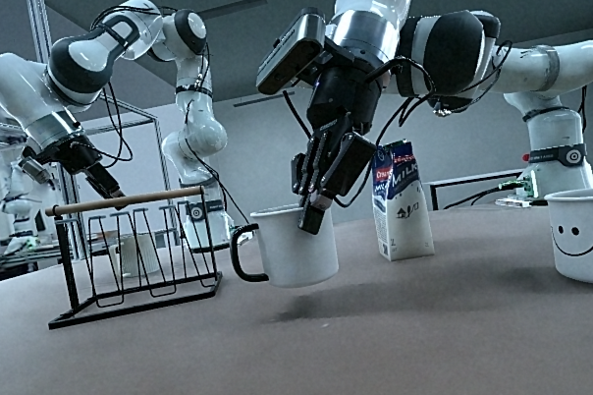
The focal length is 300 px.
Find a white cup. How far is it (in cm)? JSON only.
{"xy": [297, 265], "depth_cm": 31.1}
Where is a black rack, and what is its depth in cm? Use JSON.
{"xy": [52, 324], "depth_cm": 41.3}
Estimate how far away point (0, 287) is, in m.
0.848
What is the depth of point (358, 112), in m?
0.300
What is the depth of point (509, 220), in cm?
68.6
